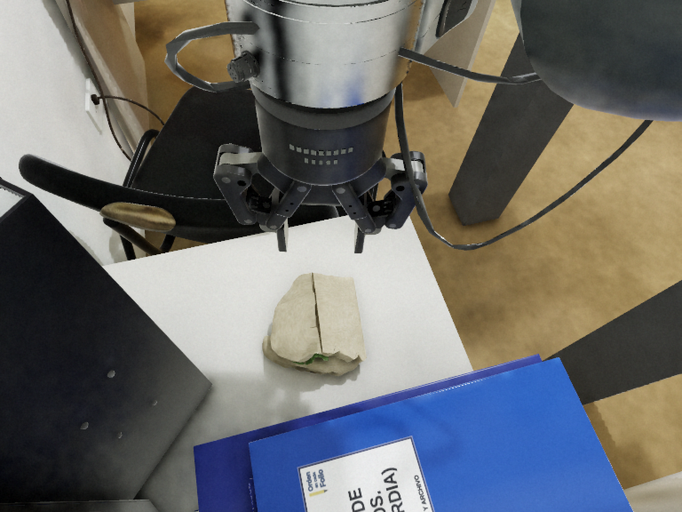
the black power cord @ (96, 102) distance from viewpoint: 43 in.
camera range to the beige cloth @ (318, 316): 18 in.
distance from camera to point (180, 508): 17 in.
